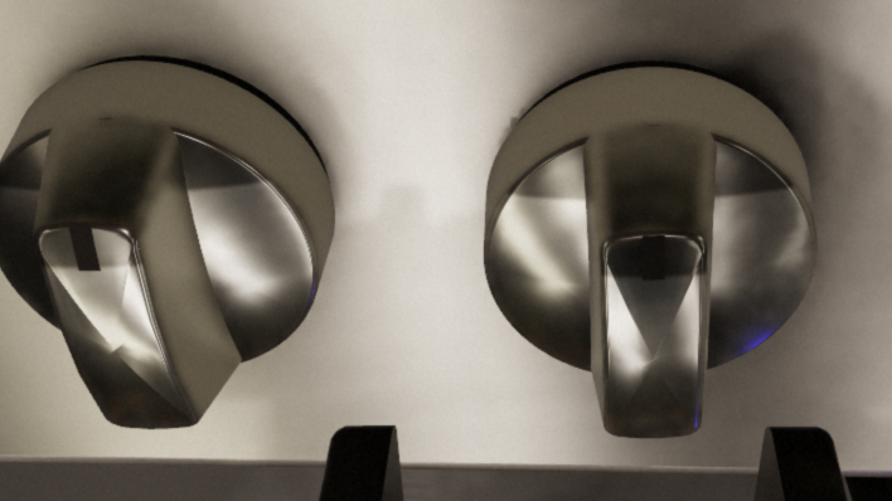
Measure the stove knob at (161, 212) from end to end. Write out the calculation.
Physical span ≈ 5.0 cm
Endpoints: (65, 76), (261, 354)
Span in pixels = √((261 − 65)² + (354 − 76)²) = 340 px
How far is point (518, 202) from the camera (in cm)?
17.5
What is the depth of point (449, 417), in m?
0.233
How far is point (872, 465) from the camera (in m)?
0.240
